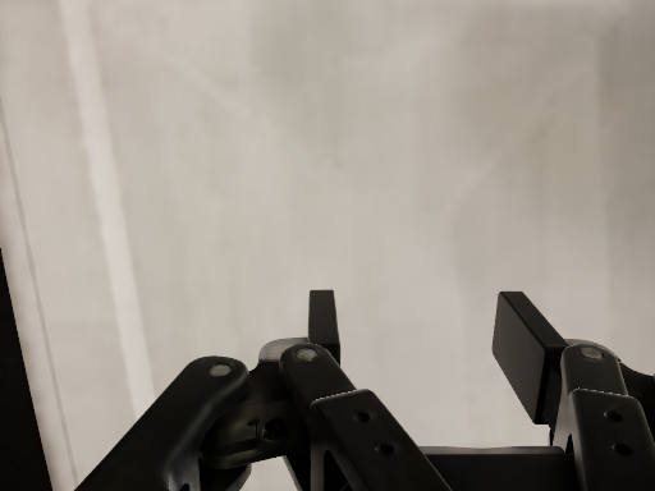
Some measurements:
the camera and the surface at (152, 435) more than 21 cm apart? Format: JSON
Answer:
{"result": false}
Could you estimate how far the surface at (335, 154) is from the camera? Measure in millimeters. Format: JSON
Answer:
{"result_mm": 286}
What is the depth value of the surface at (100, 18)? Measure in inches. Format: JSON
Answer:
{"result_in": 10}
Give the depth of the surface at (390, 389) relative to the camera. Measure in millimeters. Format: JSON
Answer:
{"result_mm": 310}
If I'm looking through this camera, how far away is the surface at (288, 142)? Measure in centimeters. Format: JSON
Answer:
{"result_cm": 28}
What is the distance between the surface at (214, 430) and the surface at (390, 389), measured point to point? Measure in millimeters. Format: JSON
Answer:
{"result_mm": 207}
